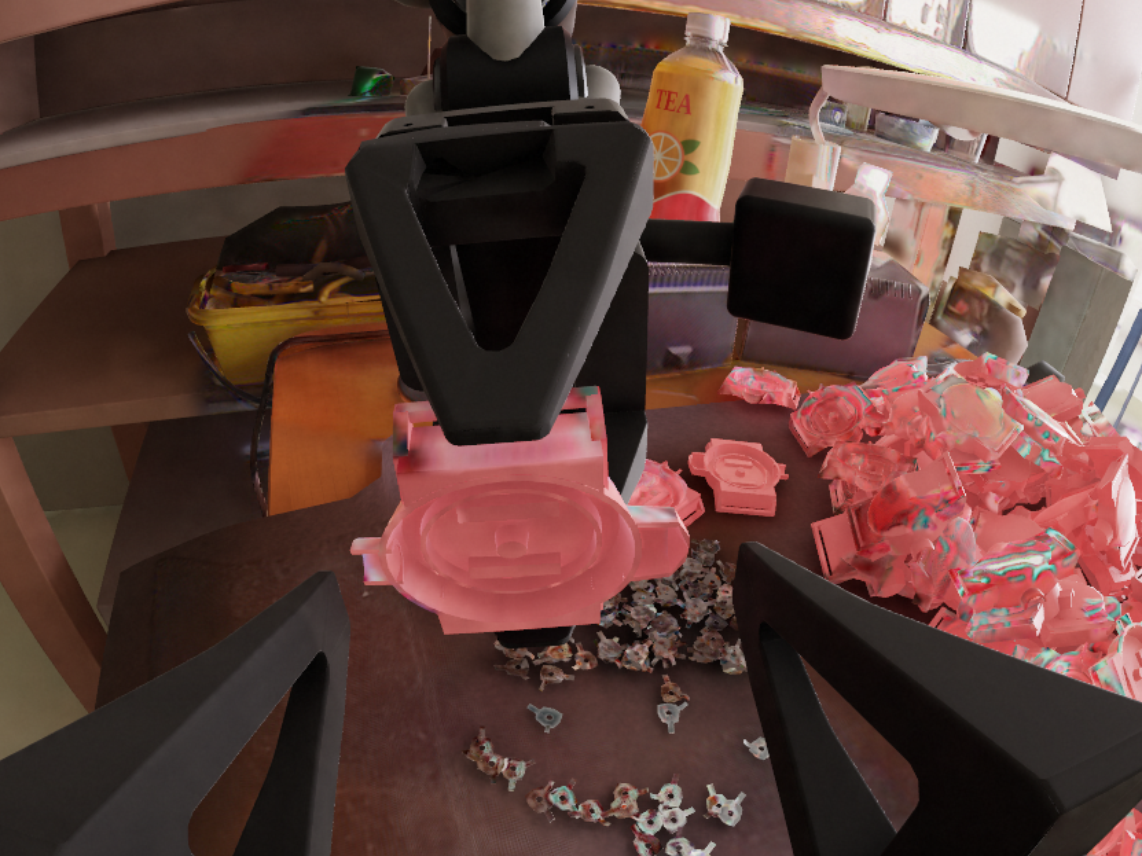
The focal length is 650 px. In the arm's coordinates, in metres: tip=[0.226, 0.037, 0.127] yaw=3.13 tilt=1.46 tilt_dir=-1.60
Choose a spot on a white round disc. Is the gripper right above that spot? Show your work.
White round disc: at (973, 102)
Spot straight below the gripper: (513, 847)
Gap right in the picture ≈ 0.090 m
Gap up in the picture ≈ 0.047 m
Picture right, in the arm's axes = (cos(yaw), sin(yaw)) = (cos(3.13), sin(3.13)) = (-1.000, 0.012)
Picture up, in the arm's axes = (-sin(yaw), cos(yaw)) = (-0.012, -1.000)
Move = gap right · picture right + gap up · picture up = 0.090 · (-1.000, 0.012) + 0.047 · (-0.012, -1.000) = (-0.091, -0.046) m
Target = tip + move = (0.226, 0.037) + (-0.091, -0.046) = (0.135, -0.009) m
Length of the move = √((-0.091)² + (-0.046)²) = 0.102 m
Lined up (within 0.02 m)? 0.102 ≥ 0.02, so no
